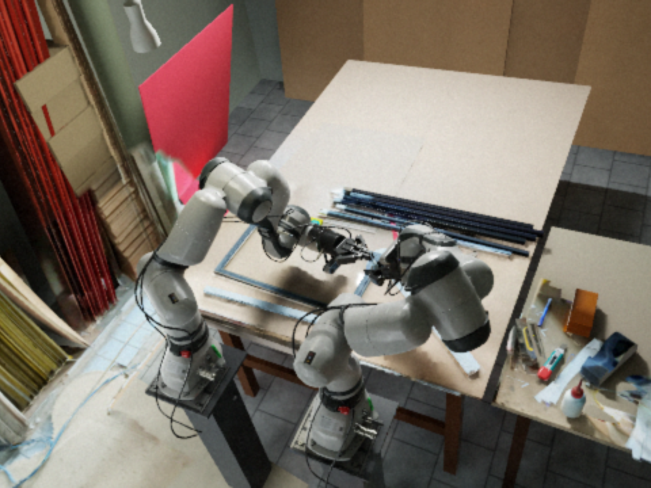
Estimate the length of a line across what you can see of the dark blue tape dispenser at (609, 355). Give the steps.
Actual span ≈ 16.2 cm
Edge pixels: (586, 378), (627, 339)
Apparent span = sqrt((627 - 586)^2 + (378 - 339)^2) = 57 px
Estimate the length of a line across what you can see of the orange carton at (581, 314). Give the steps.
Actual span ≈ 14.2 cm
Edge pixels: (577, 334), (587, 291)
Apparent span = sqrt((587 - 577)^2 + (334 - 291)^2) = 44 px
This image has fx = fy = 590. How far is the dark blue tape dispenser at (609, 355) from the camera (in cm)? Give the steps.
Distance from the camera = focal length * actual span / apparent span = 590 * 16.2 / 57 = 167.7 cm
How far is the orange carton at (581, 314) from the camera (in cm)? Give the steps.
Distance from the camera = focal length * actual span / apparent span = 590 * 14.2 / 44 = 190.4 cm
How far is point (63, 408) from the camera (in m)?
2.75
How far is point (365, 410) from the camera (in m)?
1.57
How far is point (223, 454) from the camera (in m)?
2.11
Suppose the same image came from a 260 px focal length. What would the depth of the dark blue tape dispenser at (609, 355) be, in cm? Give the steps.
Distance from the camera = focal length * actual span / apparent span = 260 * 16.2 / 57 = 73.9 cm
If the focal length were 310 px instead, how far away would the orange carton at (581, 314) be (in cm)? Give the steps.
Distance from the camera = focal length * actual span / apparent span = 310 * 14.2 / 44 = 100.0 cm
